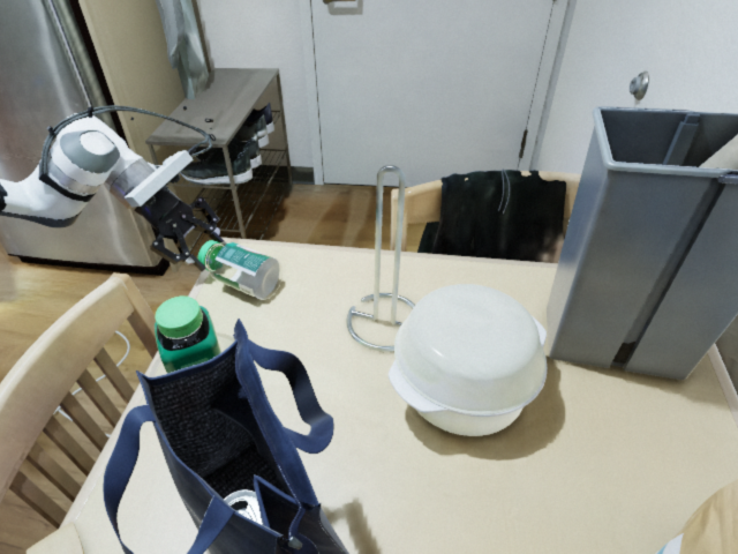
Give me the direct distance from the tall gray bin near (692, 255) to the jar near (255, 276). [cm] A rough figure will do. Say it as you would aloud.
Answer:
Sixty-three centimetres
How far into the scene is the metal paper towel holder near (398, 173), counting from the camera, in cm? A rough figure will do. Say it as you would aloud.
Answer:
Sixty-eight centimetres
I'd like the distance from the camera to the tall gray bin near (692, 255). [cm] A rough figure will do. Say it as you would aloud.
Answer:
Sixty-one centimetres
For a 8.3 centimetres opening, is the white round container near (482, 367) narrow enough? (yes/no)
Answer:
No
From this photo, how wide is the jar near (255, 276), in cm? A rough figure will do. Say it as you would aloud.
Answer:
Eight centimetres
The jar near (255, 276) or the white container near (457, 419), farther from camera?
Answer:
The jar
What length does the jar near (255, 276) have, in cm? A rough figure will do. Say it as you would aloud.
Answer:
Fifteen centimetres
